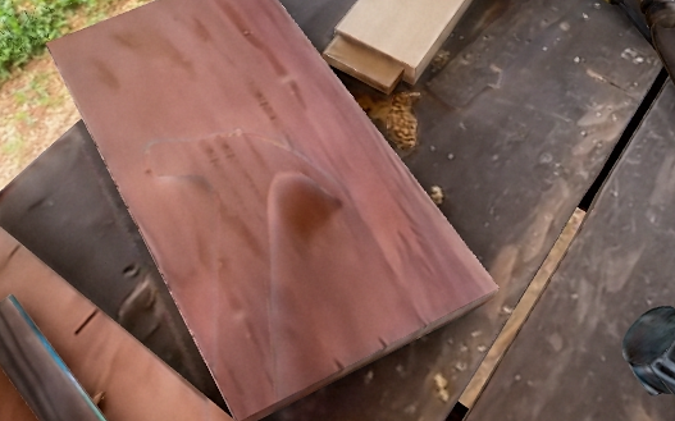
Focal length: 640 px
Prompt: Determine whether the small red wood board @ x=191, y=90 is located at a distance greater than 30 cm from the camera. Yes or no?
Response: yes

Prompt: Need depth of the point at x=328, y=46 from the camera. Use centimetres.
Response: 53.2 cm

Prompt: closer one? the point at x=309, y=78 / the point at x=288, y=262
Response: the point at x=288, y=262

